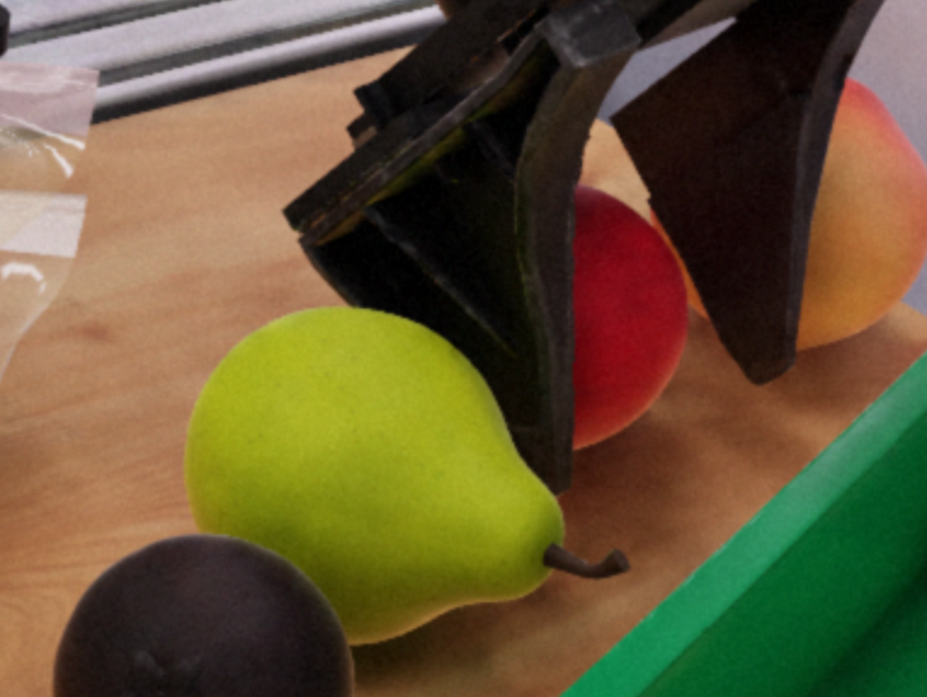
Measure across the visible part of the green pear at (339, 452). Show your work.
True span ≈ 7.2 cm
Edge pixels: (247, 337), (460, 605)
Span in the image = √((460 − 247)² + (605 − 337)²) = 342 px
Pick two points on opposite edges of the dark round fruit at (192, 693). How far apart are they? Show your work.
True span ≈ 5.6 cm
Edge pixels: (51, 693), (353, 693)
Span in the image = 353 − 51 = 302 px
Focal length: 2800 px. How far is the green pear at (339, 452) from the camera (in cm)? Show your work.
Depth = focal length × true span / span in the image = 2800 × 7.2 / 342 = 58.9 cm
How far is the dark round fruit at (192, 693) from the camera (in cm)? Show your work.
Depth = focal length × true span / span in the image = 2800 × 5.6 / 302 = 51.9 cm
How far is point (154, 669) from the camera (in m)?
0.508
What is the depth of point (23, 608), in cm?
59.1
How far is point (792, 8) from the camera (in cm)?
66.1
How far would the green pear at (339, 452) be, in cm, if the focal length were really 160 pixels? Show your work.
Depth = focal length × true span / span in the image = 160 × 7.2 / 342 = 3.4 cm
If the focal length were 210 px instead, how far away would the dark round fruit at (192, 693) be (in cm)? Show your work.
Depth = focal length × true span / span in the image = 210 × 5.6 / 302 = 3.9 cm
